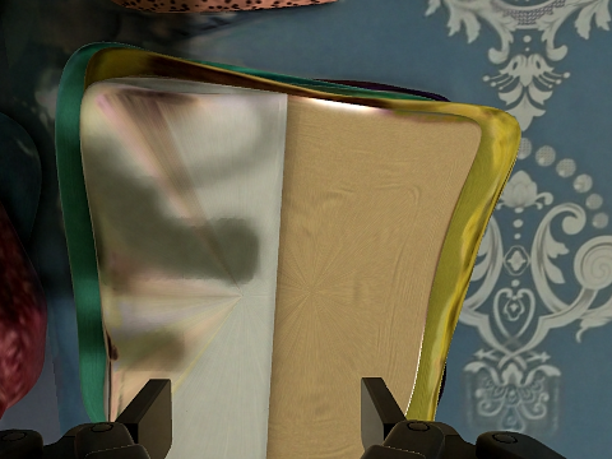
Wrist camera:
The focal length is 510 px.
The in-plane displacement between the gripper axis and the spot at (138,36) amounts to 116 millimeters left and 218 millimeters up.
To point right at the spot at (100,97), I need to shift 100 millimeters left and 133 millimeters up.
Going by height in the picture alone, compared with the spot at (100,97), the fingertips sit lower.
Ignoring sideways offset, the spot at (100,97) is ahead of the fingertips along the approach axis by 127 millimeters.
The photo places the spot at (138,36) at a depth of 433 millimeters.
